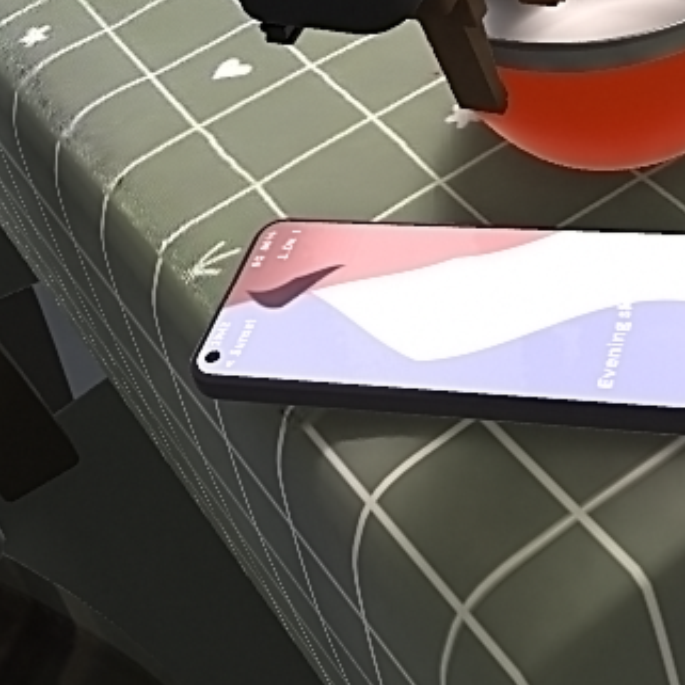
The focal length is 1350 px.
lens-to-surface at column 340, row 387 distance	38.1 centimeters.
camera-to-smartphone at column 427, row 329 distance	38.7 centimeters.
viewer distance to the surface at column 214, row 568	74.8 centimeters.
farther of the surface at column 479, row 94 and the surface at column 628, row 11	The surface at column 628, row 11.
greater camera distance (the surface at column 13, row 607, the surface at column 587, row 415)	The surface at column 13, row 607.
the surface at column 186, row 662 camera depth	71.1 centimeters.
